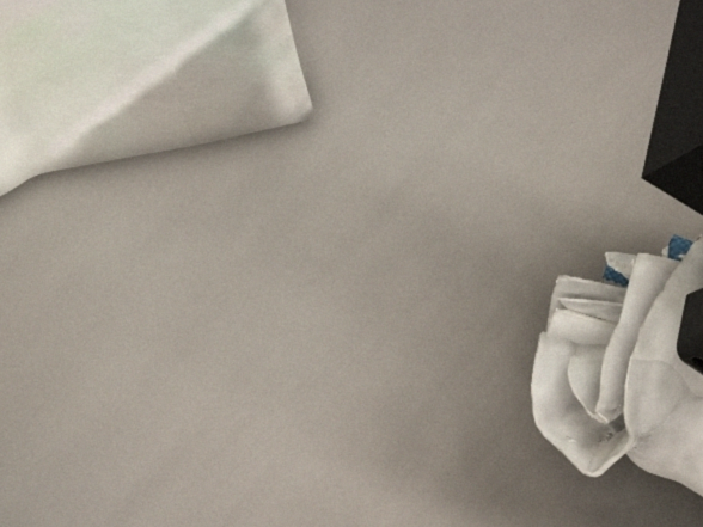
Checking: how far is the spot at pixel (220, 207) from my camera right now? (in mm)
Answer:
1116 millimetres
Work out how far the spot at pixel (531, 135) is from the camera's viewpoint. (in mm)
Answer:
1115 millimetres
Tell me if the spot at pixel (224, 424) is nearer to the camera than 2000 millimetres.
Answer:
yes
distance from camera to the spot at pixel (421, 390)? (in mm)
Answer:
1060 millimetres
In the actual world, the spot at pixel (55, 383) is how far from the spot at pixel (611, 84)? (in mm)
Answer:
227 millimetres
